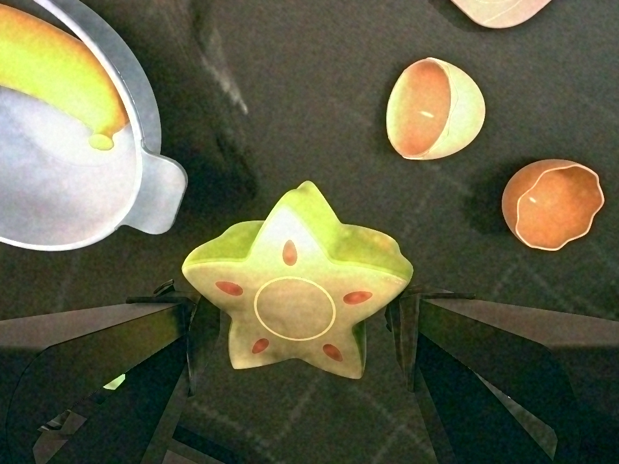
1. Compared to 80 mm, is the egg shell @ 443,98 wider?
No
2. From the camera, how far is the egg shell @ 443,98 in mm?
215 mm
